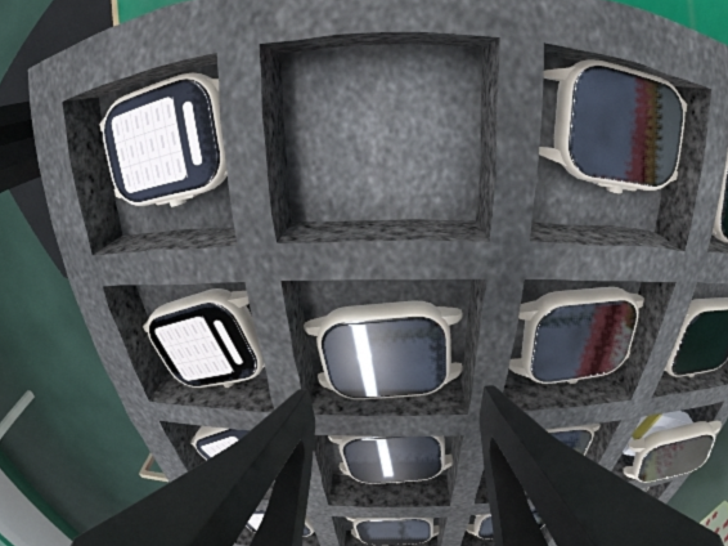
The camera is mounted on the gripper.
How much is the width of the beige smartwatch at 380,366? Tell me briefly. Looks like 0.046 m.
